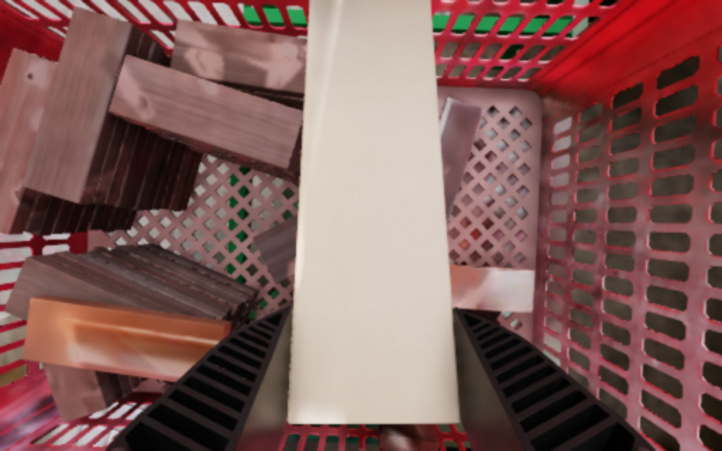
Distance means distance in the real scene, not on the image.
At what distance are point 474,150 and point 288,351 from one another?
0.365 meters

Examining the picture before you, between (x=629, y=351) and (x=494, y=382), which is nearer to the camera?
(x=494, y=382)

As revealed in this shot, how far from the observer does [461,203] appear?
38.9 cm

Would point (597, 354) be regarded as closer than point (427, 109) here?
No

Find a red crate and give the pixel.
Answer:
(671, 28)

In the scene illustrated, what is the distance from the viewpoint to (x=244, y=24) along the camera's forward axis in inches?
10.98

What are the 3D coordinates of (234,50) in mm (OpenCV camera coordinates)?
(-108, -150, 264)

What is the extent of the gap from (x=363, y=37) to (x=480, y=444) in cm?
13.2

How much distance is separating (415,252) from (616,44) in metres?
0.320

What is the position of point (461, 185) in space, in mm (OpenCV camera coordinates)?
(126, -50, 389)

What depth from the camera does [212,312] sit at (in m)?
0.282

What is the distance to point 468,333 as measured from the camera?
0.267 ft

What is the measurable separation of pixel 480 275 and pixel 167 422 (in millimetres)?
324

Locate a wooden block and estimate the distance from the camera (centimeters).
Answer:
(138, 334), 23.0 centimeters

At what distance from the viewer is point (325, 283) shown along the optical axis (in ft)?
0.303

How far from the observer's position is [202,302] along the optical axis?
29.3 cm

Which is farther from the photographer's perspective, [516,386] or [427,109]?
[427,109]

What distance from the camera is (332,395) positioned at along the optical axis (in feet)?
0.279

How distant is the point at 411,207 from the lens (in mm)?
98
